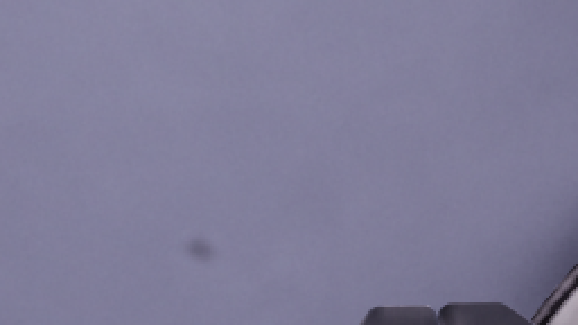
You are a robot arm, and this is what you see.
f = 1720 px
The depth of the spot at pixel [574, 107] is 22.9 centimetres.
The distance between the lens and the spot at pixel [19, 132] is 24.4 centimetres.
The camera sees the spot at pixel [382, 125] at a depth of 23.4 centimetres.
The distance from the camera to the spot at pixel [549, 238] is 22.7 centimetres.
In camera coordinates, the spot at pixel [23, 100] has a depth of 24.5 centimetres.
The distance between the lens and the spot at pixel [346, 287] is 23.0 centimetres.
